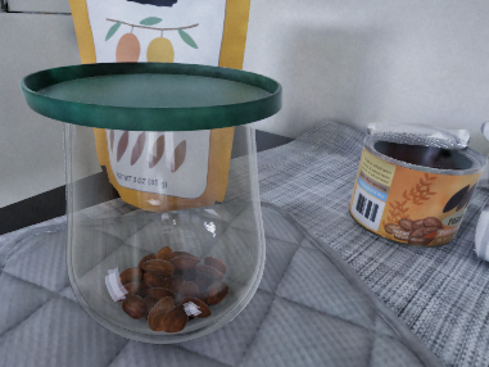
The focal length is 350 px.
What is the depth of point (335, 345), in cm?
16.3
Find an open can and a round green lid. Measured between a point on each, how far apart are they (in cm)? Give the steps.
Open can: at (415, 213), depth ~ 24.6 cm
Round green lid: at (235, 94), depth ~ 13.3 cm
Offset across the image ~ 13.6 cm
Depth offset = 24.6 - 13.3 = 11.3 cm
Total distance = sqrt(offset across the image**2 + depth offset**2) = sqrt(13.6**2 + 11.3**2) = 17.7 cm
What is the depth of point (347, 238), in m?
0.266
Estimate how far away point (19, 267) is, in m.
0.201
